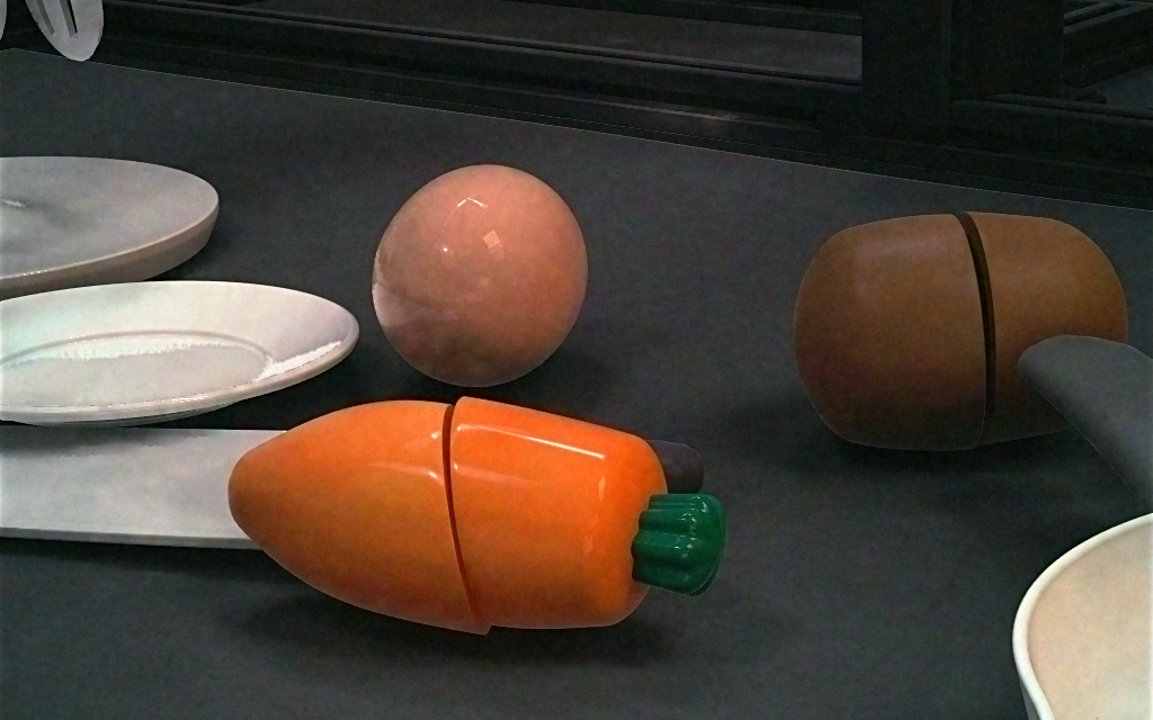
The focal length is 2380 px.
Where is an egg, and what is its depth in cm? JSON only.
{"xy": [489, 300], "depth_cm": 46.9}
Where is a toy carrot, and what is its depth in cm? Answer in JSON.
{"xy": [526, 505], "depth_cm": 35.6}
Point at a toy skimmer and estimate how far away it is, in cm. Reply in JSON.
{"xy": [76, 43], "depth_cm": 61.4}
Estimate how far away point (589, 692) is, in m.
0.36
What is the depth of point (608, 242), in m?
0.60
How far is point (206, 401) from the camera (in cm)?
45.8
